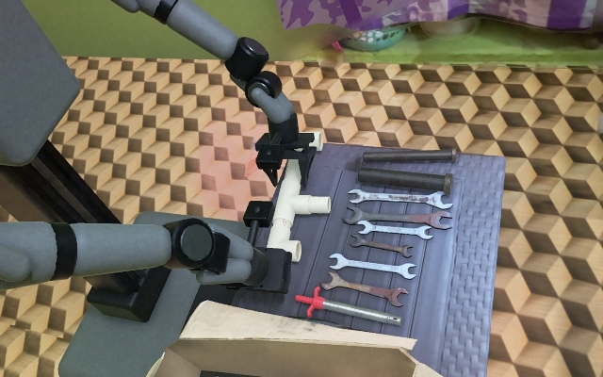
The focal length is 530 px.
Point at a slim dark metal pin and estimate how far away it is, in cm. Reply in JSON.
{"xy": [418, 154], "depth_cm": 100.7}
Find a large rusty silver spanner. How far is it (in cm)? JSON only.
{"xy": [407, 198], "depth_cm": 97.0}
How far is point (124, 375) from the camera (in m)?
1.139
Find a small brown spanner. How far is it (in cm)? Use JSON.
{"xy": [365, 242], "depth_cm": 93.3}
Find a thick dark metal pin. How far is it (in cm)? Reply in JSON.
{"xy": [369, 174], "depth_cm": 99.3}
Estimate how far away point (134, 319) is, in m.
1.196
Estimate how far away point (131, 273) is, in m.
1.155
